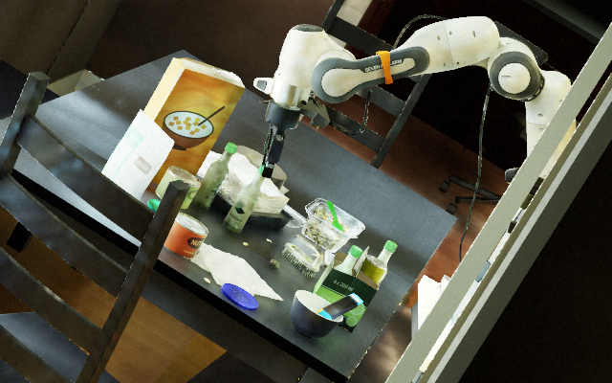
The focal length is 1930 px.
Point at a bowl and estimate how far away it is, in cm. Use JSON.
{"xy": [300, 312], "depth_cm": 402.6}
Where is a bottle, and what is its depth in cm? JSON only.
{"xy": [216, 172], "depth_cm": 443.4}
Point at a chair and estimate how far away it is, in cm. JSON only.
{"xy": [40, 344], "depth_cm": 403.9}
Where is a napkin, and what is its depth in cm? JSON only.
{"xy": [226, 272], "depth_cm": 413.8}
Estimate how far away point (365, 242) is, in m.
4.93
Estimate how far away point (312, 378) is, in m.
4.01
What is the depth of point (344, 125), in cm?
623.7
